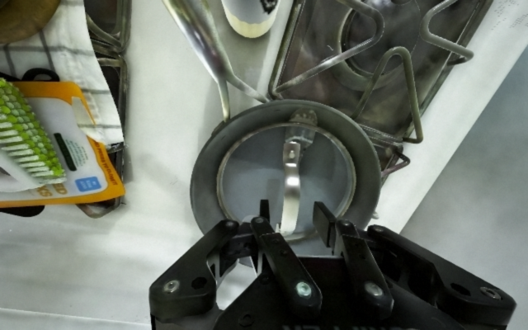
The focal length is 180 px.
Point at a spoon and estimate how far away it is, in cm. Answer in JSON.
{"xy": [306, 117], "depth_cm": 18.5}
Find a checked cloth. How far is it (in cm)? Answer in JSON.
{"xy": [64, 49], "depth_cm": 17.0}
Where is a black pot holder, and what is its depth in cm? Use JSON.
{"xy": [27, 77], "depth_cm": 17.4}
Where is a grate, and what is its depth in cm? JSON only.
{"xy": [451, 47], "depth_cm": 19.6}
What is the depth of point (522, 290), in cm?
20.3
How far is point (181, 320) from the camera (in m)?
0.064
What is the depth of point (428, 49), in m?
0.249
